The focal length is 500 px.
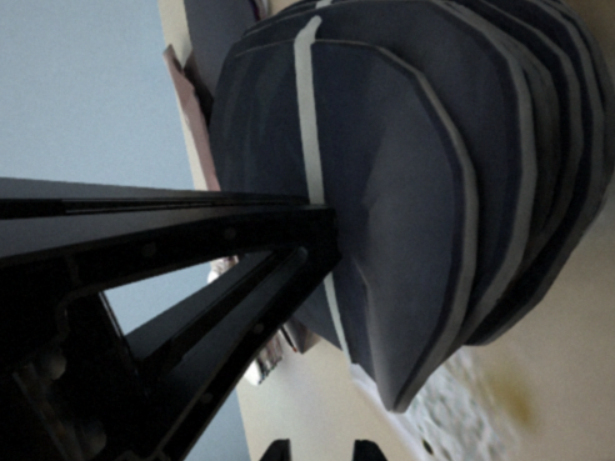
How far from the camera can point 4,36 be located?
1.141 metres

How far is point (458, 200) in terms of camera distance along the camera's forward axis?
0.197ft

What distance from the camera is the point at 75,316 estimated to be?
99 mm

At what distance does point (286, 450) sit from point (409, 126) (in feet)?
0.196

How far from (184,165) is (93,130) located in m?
0.279

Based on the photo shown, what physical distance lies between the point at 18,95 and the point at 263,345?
1335 millimetres

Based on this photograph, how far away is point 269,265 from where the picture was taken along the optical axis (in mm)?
130

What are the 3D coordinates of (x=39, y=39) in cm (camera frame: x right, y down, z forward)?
(-62.8, -44.8, 117.7)

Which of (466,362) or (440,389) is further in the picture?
(440,389)

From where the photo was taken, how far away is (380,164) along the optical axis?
0.098m

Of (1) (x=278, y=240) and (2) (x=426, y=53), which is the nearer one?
(2) (x=426, y=53)

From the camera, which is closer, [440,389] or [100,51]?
[440,389]

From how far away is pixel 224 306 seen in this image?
0.128m

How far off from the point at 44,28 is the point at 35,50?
5.7cm

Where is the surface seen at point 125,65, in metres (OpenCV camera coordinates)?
(-0.471, -0.427, 1.301)

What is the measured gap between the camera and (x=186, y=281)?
5.699 ft

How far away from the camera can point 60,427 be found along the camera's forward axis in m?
0.087

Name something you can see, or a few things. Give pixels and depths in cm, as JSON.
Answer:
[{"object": "dark insole", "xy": [395, 221], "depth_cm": 8.8}]
